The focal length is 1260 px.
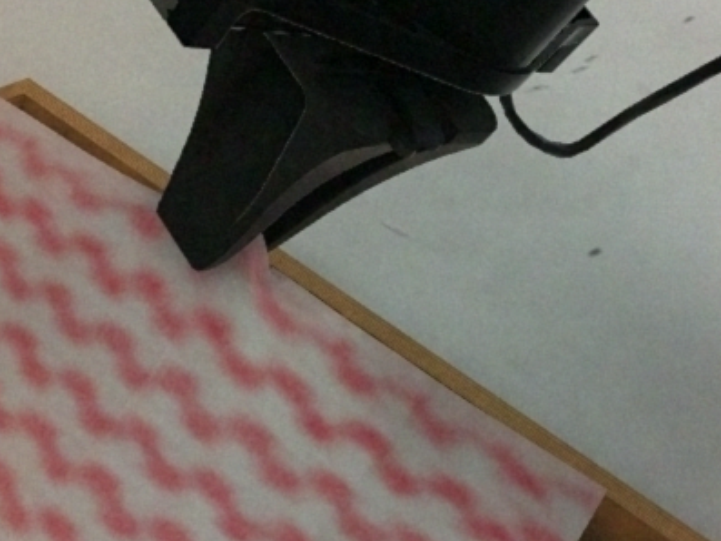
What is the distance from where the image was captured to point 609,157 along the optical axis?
525 mm

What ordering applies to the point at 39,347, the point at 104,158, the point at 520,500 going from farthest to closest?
the point at 104,158 → the point at 39,347 → the point at 520,500

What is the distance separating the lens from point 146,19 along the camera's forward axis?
0.56 m

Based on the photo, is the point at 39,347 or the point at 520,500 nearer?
the point at 520,500

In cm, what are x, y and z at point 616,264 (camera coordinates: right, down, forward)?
(9.4, -0.2, 46.5)

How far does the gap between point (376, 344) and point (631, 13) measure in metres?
0.39

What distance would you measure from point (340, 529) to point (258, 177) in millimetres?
84

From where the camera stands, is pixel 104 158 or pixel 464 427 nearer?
pixel 464 427

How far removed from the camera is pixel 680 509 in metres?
0.37

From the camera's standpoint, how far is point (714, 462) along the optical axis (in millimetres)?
388

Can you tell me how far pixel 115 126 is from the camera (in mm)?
492

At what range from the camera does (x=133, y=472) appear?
0.31 m

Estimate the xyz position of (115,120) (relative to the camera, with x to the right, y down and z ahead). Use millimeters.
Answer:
(-95, -58, 495)

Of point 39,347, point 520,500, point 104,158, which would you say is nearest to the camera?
point 520,500

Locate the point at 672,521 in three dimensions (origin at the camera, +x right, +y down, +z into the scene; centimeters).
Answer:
(8.3, 6.7, 33.1)

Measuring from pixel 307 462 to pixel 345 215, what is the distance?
177 millimetres

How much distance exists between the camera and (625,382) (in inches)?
16.22

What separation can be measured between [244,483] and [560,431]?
0.12 meters

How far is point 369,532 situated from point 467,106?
10.2 cm

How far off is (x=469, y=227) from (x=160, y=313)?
17.7cm

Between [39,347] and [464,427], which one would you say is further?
[39,347]

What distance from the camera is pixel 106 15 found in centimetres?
56.2

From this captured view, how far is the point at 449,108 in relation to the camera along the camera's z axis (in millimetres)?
290
